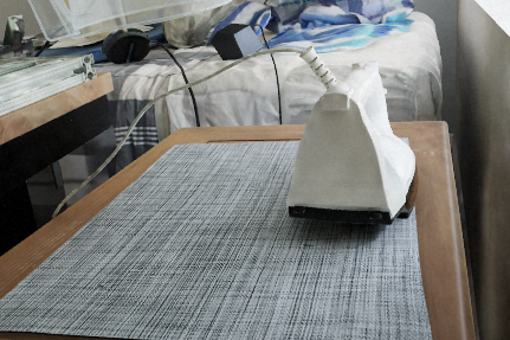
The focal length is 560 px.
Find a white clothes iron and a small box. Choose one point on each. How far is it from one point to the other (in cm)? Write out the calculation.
White clothes iron: at (376, 183), depth ≈ 46.5 cm
Small box: at (230, 45), depth ≈ 134.5 cm
Offset across the image ≈ 34.9 cm
Depth offset = 134.5 − 46.5 = 88.0 cm
Total distance = √(offset across the image² + depth offset²) = √(34.9² + 88.0²) = 94.7 cm
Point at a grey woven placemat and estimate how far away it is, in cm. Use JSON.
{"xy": [281, 277], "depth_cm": 44.4}
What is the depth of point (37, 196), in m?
1.32
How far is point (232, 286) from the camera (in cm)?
44.0
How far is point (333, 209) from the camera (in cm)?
48.4
